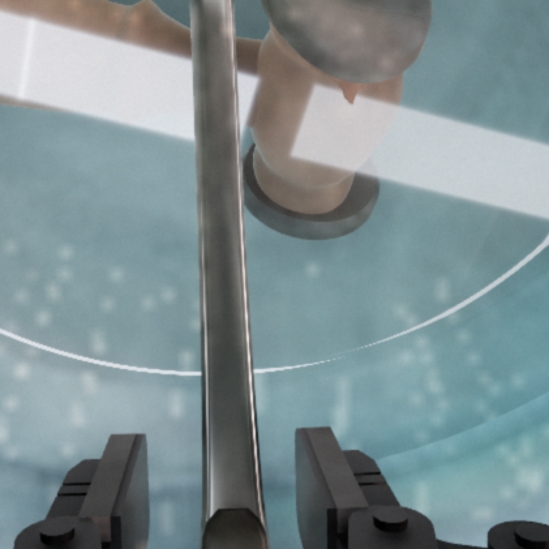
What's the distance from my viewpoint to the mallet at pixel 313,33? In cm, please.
around 13.7 cm

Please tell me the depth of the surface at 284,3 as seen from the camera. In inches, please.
around 5.4 in

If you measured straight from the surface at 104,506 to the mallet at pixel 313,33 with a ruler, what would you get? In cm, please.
around 9.0 cm

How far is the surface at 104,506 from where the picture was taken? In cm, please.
around 11.8 cm

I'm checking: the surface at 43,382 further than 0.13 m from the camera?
yes

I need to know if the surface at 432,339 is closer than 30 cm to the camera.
yes

